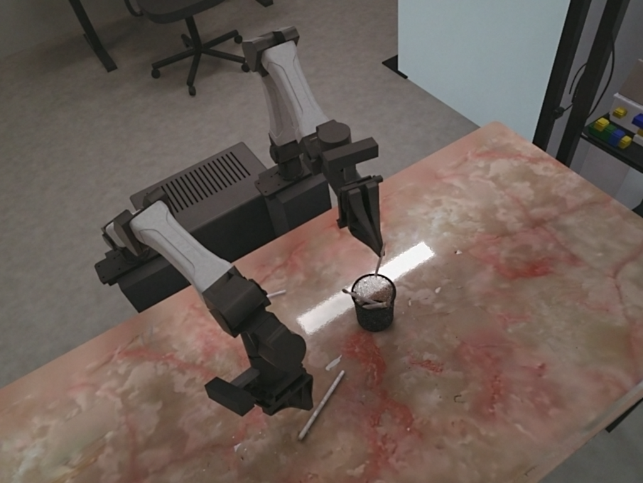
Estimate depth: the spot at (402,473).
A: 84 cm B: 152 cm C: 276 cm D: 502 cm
A
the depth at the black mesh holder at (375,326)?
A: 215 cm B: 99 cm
B
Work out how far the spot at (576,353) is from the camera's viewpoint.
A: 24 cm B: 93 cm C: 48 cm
B
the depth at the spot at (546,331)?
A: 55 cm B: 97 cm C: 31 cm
B
